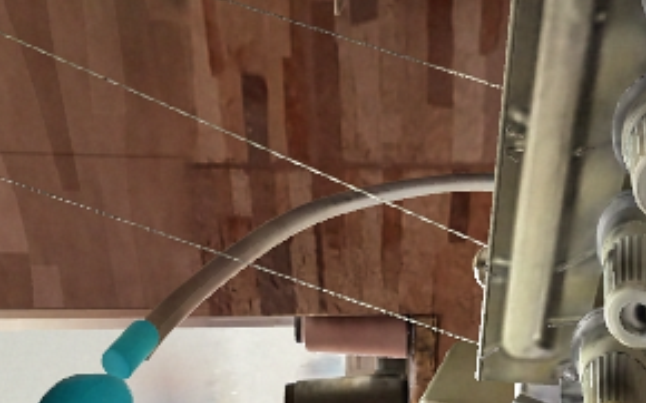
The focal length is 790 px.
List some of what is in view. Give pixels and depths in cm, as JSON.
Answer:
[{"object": "olive thread cone", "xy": [326, 395], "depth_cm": 77.9}]

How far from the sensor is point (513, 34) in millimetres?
187

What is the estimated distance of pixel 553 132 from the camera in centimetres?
19.4

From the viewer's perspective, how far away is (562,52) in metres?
0.19

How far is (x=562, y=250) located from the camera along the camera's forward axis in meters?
0.21

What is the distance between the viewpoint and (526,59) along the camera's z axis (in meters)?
0.19

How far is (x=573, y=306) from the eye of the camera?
0.699 ft

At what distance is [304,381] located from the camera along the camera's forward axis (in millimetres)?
792
